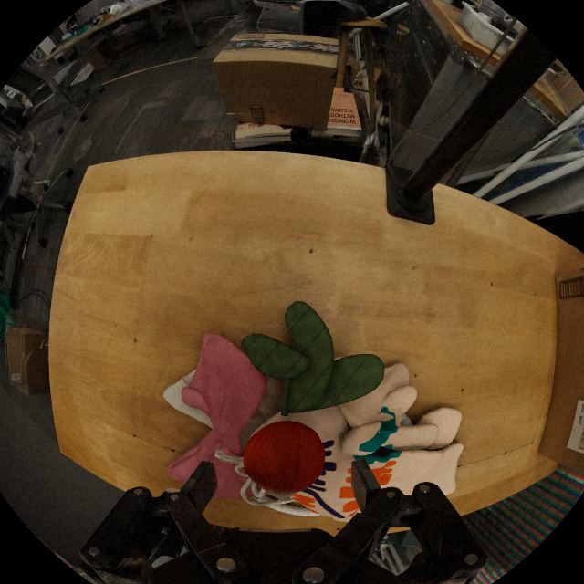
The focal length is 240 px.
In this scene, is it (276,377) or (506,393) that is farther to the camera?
(506,393)

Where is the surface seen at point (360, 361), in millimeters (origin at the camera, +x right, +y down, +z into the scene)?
(58, 59, 194)

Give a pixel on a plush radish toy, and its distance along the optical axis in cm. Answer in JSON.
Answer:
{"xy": [336, 385], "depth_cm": 18.7}

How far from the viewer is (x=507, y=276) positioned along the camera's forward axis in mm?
294

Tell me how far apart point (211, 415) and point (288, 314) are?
13.4 cm

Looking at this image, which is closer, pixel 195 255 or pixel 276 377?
pixel 276 377

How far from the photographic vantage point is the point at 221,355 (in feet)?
0.790

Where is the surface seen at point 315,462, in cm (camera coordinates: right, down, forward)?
(1.5, 11.1, 13.2)

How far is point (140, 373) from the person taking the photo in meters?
0.280

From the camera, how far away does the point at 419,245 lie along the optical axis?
29.8cm

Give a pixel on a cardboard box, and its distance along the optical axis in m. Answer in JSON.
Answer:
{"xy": [251, 72], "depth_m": 0.467}

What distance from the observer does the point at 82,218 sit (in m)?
0.308

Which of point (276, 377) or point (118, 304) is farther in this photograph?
point (118, 304)

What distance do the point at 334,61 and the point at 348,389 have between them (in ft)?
2.381

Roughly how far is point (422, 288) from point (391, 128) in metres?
1.282

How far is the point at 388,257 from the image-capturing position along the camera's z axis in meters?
0.296

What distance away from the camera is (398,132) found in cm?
96.1

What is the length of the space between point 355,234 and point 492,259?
0.241 m

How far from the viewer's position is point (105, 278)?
0.295 m

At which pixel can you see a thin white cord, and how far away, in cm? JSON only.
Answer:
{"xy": [238, 471], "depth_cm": 19.9}
